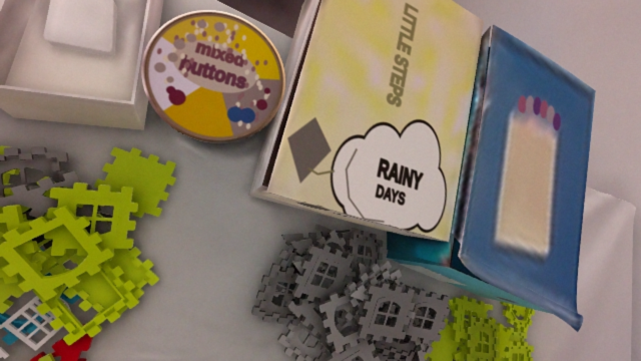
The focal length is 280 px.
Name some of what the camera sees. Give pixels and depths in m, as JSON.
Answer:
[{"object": "grey window tile", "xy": [395, 332], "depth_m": 0.265}, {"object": "interlocking tile", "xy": [436, 336], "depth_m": 0.295}, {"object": "blue box", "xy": [506, 234], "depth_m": 0.261}, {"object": "green frame tile", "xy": [17, 264], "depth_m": 0.188}, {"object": "yellow shoebox", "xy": [396, 149], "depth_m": 0.230}]

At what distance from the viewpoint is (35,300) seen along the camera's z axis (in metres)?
0.206

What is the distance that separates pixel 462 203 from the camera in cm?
24.7

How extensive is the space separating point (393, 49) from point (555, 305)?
281 mm

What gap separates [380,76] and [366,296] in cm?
19.4

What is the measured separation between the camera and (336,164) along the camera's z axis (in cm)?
20.9

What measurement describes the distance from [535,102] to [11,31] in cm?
45.2

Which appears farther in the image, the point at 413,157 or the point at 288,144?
the point at 413,157

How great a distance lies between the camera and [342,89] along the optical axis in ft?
0.713

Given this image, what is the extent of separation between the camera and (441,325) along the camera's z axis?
295 millimetres

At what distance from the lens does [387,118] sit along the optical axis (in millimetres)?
230

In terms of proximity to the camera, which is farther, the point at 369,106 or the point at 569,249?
the point at 569,249

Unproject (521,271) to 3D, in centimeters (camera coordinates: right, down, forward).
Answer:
(18.8, 8.5, 26.3)

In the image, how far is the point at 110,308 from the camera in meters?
0.218

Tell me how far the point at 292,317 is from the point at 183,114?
205 mm

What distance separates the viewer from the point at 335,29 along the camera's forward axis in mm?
221

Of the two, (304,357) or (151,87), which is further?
(304,357)

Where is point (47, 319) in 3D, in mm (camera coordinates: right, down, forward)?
(-201, 102, 207)
